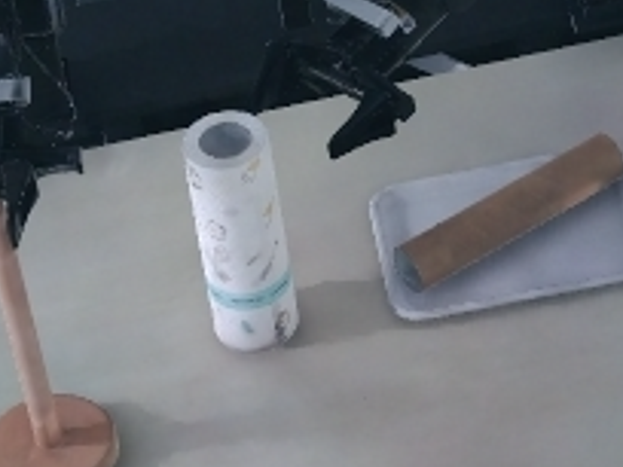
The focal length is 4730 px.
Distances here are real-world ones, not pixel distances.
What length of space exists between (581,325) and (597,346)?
0.034 m

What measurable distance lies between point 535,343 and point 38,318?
1.638 ft

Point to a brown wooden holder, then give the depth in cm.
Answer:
(44, 434), 446.6 cm

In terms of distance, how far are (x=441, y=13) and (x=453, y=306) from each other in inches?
11.19

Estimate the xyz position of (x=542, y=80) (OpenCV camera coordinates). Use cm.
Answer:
(23.4, -15.5, 480.4)

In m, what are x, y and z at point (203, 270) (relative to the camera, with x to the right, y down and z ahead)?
(-0.107, 0.036, 4.666)

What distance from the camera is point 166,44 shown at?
16.018 ft

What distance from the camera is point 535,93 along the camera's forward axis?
4.792 meters

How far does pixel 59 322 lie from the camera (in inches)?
182.66

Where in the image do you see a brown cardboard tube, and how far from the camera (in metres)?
[560, 190], 4.617 metres

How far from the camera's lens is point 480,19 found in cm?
484.2

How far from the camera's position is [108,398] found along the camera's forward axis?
4551mm

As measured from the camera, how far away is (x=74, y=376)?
15.024 feet

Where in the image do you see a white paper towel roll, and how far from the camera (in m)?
(227, 190), 4.420 m

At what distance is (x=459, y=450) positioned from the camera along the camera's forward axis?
174.61 inches

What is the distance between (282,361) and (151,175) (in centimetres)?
31.9

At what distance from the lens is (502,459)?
4419 millimetres
